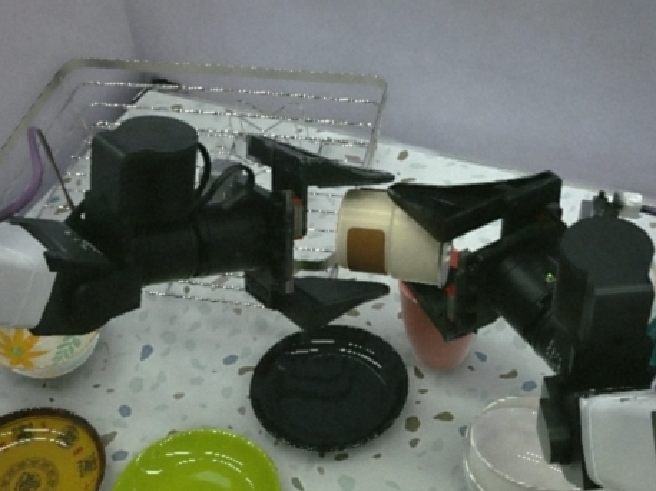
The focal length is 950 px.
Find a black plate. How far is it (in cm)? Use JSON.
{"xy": [327, 375], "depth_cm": 92.3}
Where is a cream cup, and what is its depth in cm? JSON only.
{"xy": [361, 239], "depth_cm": 72.3}
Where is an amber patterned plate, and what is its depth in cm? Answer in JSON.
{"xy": [37, 478], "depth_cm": 86.4}
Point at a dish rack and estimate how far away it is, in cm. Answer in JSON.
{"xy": [26, 122], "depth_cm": 107.3}
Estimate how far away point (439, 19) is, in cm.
105.4
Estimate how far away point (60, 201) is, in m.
1.142
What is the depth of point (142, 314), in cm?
100.3
